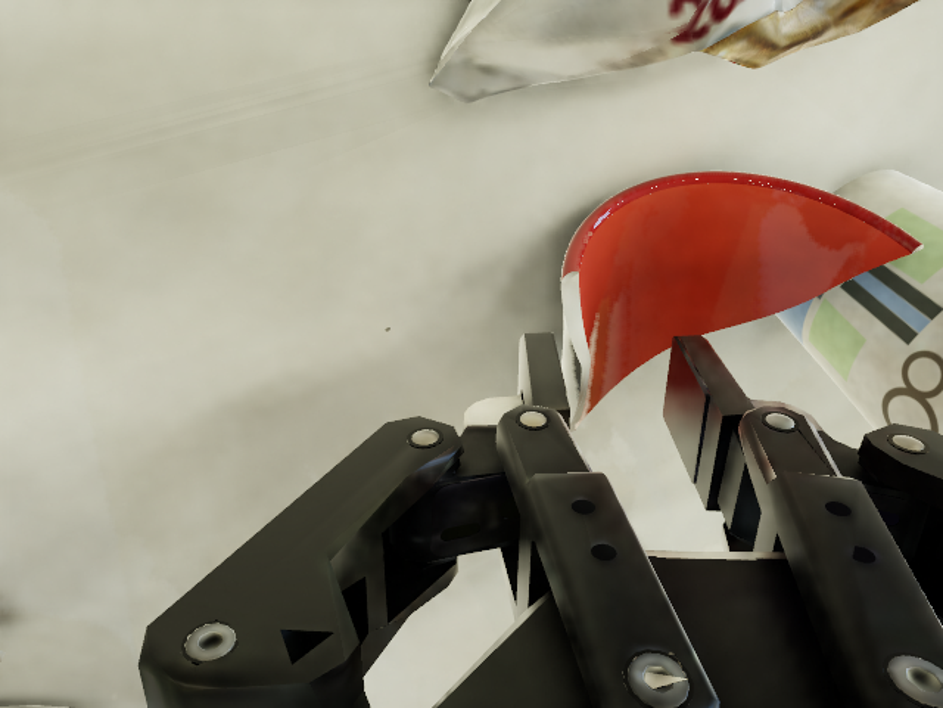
Please tell me how far I should go up or down in the tool frame to center on the point at (699, 255). [cm] Answer in JSON. Count down as positive.
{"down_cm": -1.6}
How far is the point at (942, 347) from the end effector fingertips, in cm? Answer in JSON.
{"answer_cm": 8.8}
tool tip to the point at (734, 313), distance please
[cm] Answer in JSON.
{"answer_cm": 6.0}
